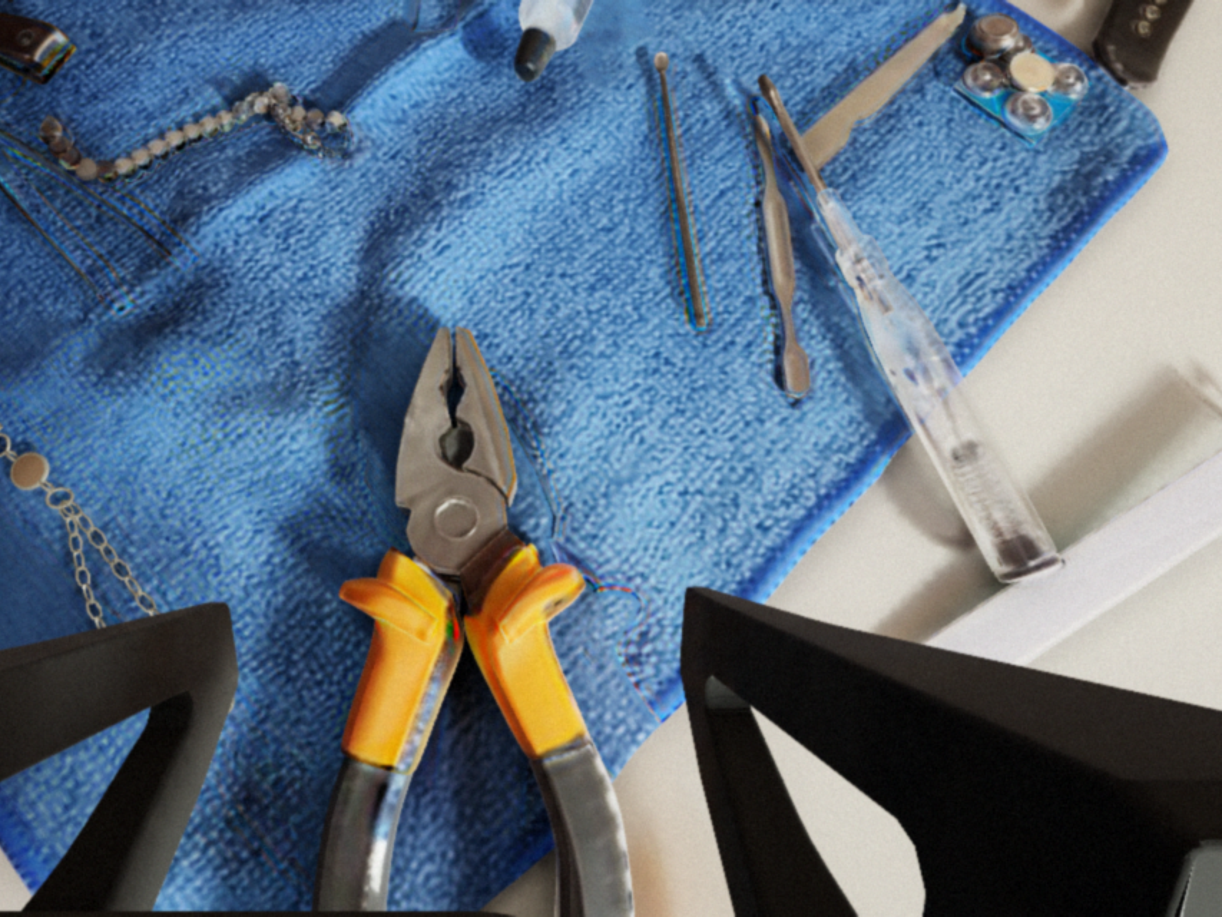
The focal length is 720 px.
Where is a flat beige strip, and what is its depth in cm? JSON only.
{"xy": [834, 139], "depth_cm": 19.1}
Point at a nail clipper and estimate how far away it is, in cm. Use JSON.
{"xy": [36, 60], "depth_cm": 18.7}
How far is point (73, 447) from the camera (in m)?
0.167
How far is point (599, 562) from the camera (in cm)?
16.0
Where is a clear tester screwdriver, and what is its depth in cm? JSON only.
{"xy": [929, 364], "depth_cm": 16.0}
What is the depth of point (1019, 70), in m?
0.194
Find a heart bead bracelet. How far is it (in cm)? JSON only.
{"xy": [66, 159], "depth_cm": 18.7}
